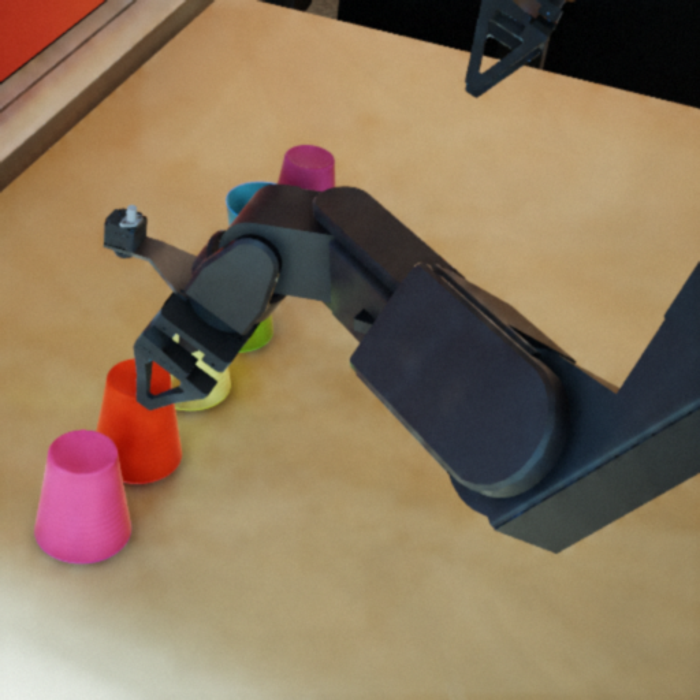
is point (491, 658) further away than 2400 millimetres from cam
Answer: Nope.
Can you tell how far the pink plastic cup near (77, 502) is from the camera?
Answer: 1055 millimetres.
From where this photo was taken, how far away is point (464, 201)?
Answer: 1575 millimetres.
